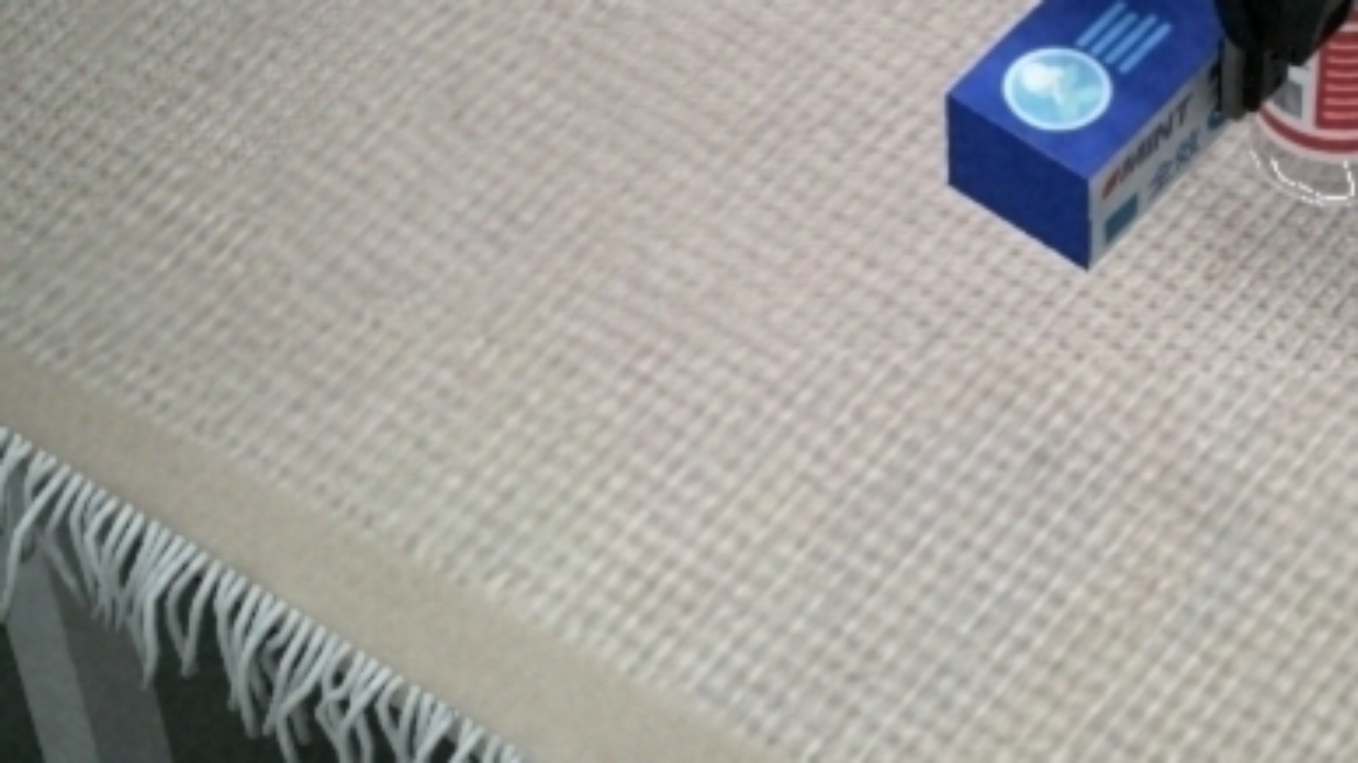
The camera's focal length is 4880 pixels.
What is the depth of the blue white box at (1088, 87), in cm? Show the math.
Real span ≈ 6.9 cm
Endpoints: (1022, 21), (1179, 178)
Apparent span = sqrt((1179 - 1022)^2 + (178 - 21)^2) = 222 px
Depth = focal length * real span / apparent span = 4880 * 6.9 / 222 = 151.7 cm
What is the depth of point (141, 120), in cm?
185.4
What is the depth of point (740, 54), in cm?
186.9
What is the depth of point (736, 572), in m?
1.715
